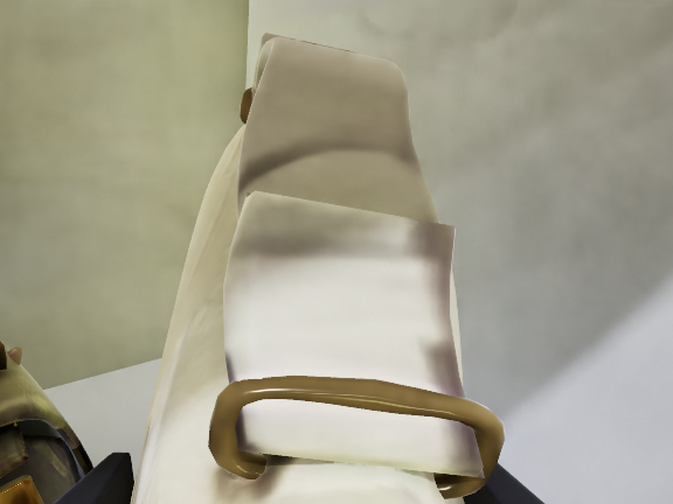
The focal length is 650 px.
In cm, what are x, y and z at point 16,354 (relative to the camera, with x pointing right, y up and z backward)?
(-8.6, -2.8, -17.2)

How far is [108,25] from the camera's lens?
0.335 metres

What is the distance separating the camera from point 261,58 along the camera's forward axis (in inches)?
6.67

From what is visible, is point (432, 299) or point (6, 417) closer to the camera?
point (432, 299)

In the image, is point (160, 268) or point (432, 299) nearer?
point (432, 299)

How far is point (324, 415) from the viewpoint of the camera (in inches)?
2.57

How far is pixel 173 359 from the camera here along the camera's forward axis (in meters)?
0.105

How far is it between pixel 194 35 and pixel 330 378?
13.29 inches

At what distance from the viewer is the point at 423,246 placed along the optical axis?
7.6 cm

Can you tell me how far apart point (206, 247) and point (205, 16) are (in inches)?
10.62

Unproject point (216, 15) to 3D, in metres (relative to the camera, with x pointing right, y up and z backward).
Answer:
(-0.069, 0.136, -0.368)

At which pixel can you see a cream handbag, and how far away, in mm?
(318, 215), 75 mm

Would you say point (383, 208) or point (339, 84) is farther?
point (339, 84)

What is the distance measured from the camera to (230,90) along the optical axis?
0.391m

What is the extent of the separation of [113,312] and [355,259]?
35.6 centimetres

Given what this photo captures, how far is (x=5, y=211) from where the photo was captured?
13.30 inches

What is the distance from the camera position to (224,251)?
124mm
